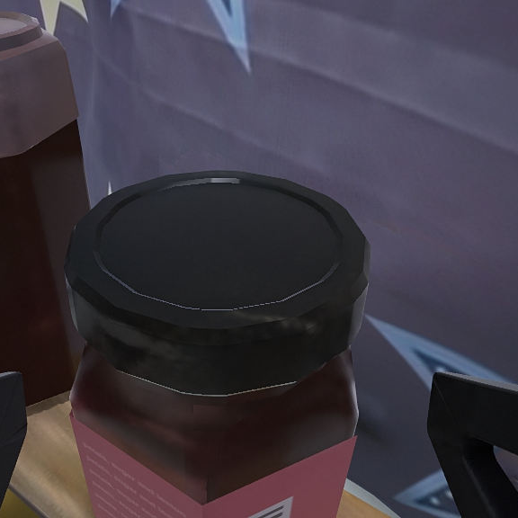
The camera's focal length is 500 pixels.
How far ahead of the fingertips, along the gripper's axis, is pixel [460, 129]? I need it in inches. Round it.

Approx. 3 in

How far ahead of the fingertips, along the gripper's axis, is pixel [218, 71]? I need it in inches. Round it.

Approx. 6 in

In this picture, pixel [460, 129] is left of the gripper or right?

Right

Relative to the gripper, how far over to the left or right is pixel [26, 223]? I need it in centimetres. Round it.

Left by 5 cm

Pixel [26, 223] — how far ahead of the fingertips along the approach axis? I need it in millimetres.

Approx. 32 mm

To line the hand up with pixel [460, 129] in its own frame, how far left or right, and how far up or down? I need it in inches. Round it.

Right by 3 in; up by 2 in

